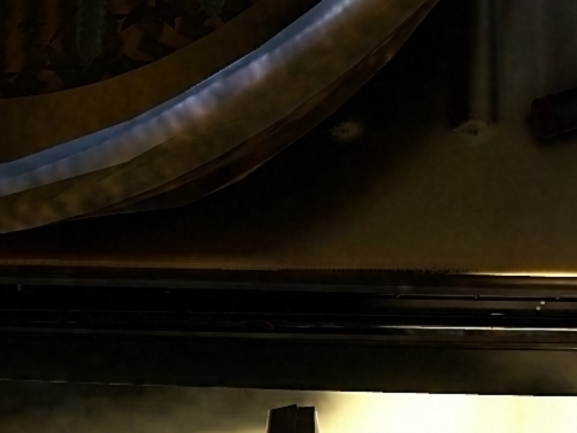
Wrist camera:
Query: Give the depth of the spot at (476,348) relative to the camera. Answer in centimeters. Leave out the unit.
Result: 16
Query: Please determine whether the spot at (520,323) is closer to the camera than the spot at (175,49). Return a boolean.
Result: False
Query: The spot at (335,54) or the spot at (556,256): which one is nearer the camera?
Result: spot at (335,54)
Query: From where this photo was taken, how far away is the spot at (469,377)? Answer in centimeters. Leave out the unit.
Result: 16
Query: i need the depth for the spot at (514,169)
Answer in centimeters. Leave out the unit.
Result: 16
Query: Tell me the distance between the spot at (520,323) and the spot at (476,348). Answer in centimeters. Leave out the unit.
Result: 19
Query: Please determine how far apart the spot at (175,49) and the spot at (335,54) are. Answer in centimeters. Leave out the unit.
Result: 7
